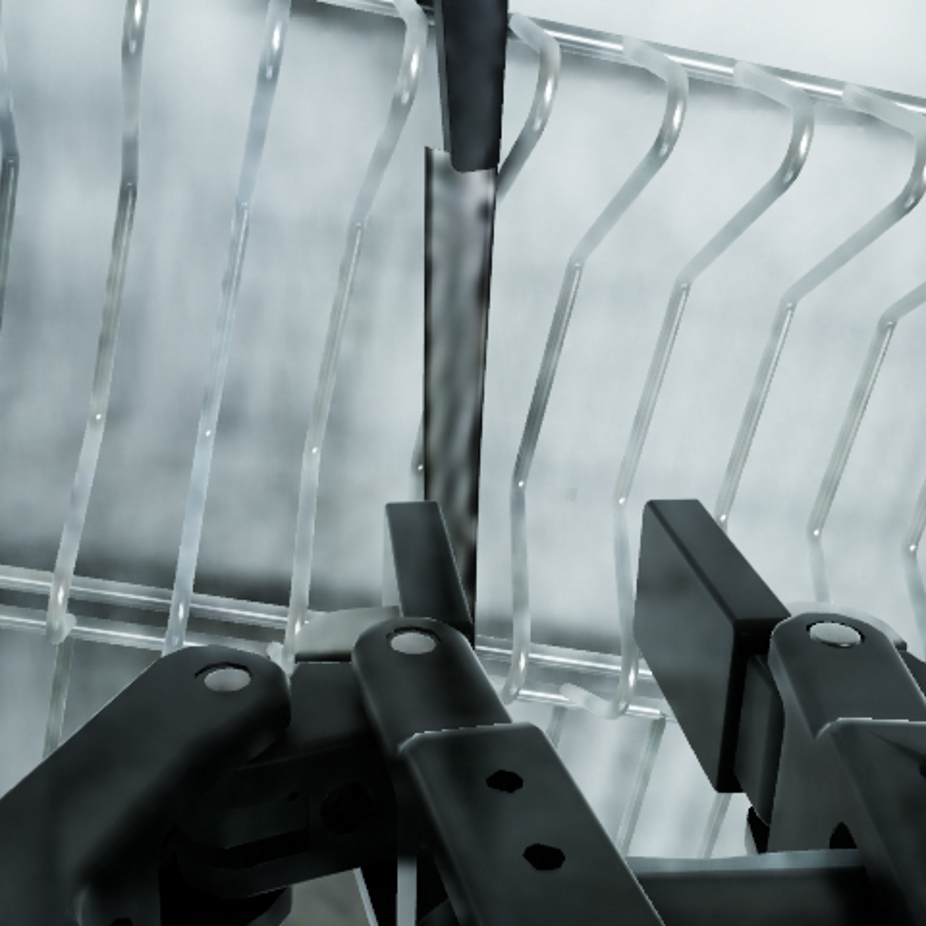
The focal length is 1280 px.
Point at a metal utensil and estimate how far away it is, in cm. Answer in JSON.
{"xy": [458, 203], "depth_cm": 24.3}
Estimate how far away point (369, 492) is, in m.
0.311
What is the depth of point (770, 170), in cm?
28.9
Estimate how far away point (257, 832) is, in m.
0.121
